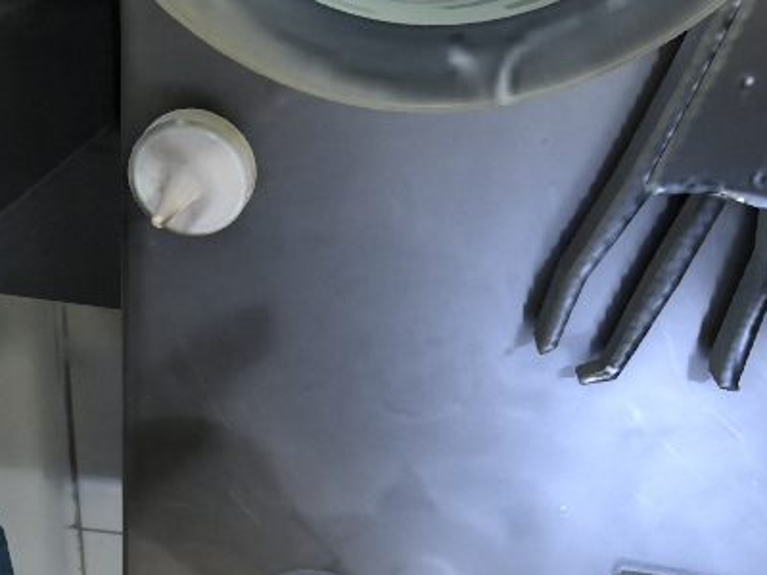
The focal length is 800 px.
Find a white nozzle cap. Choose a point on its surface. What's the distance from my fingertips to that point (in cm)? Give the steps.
Where the fingertips would meet: at (424, 573), depth ~ 9.4 cm
White nozzle cap: at (177, 184), depth ~ 26.1 cm
Ahead = object depth - fingertip depth = 26.1 - 9.4 = 16.7 cm
Right of the fingertips ~ -7.0 cm
Down from the fingertips ~ -7.1 cm
Straight-line distance = sqrt(ahead**2 + right**2 + down**2) = sqrt(16.7**2 + (-7.0)**2 + (-7.1)**2) = 19.4 cm
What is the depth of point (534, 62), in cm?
9.3
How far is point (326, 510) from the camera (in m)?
0.365
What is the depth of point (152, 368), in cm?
33.2
